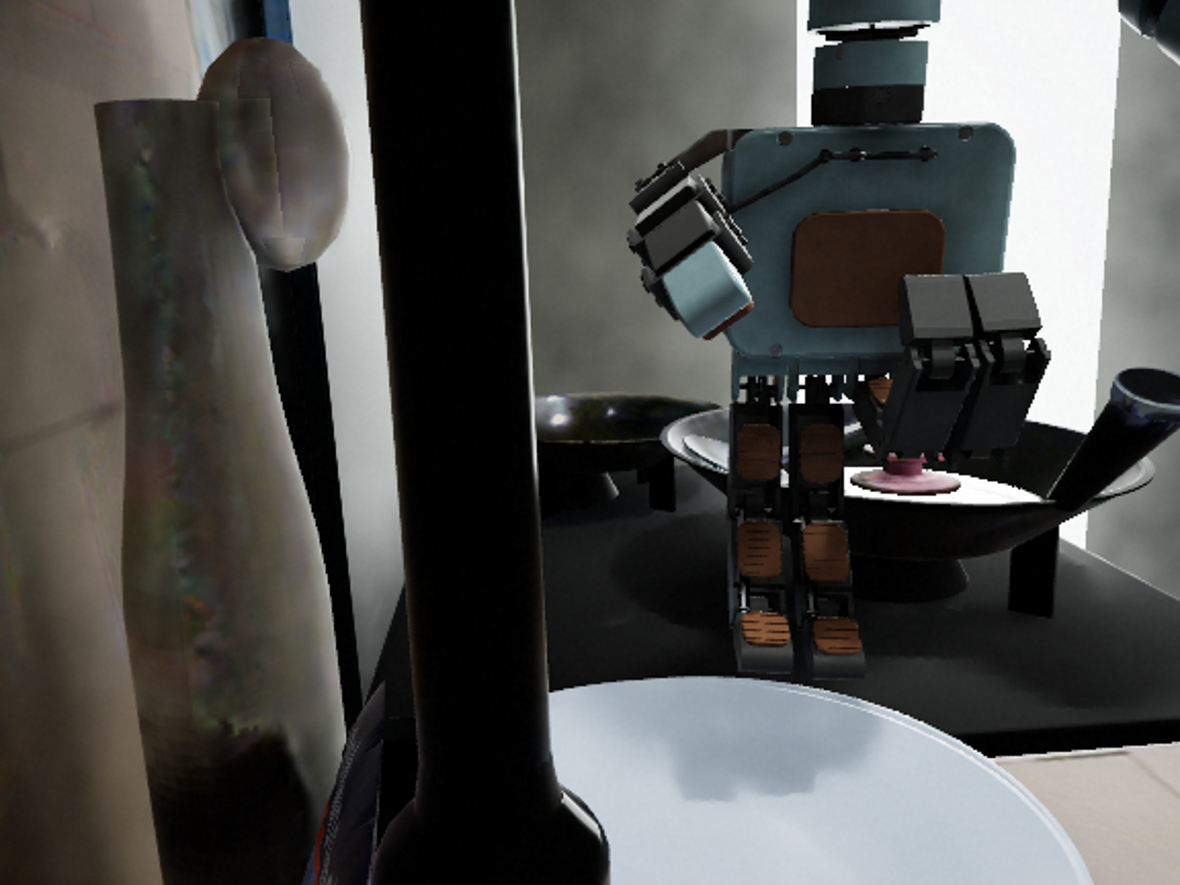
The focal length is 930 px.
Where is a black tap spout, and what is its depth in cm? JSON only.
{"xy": [429, 271], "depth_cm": 14.8}
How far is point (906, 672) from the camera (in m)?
0.572
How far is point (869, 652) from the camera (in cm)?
60.2
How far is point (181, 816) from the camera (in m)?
0.201
